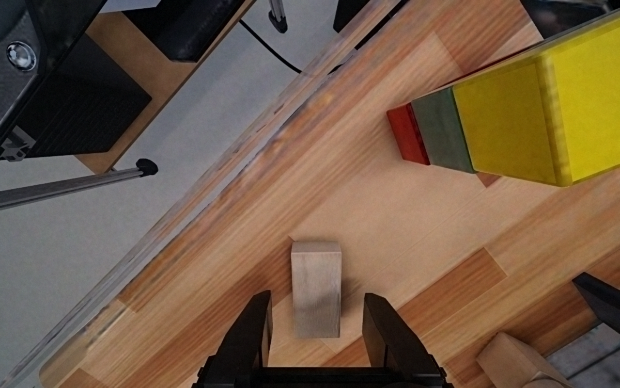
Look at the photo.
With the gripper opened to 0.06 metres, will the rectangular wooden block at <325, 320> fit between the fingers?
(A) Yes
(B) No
A
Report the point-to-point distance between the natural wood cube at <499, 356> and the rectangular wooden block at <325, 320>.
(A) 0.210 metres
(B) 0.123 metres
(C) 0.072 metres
B
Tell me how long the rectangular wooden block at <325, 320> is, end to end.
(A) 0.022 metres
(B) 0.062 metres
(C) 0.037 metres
B
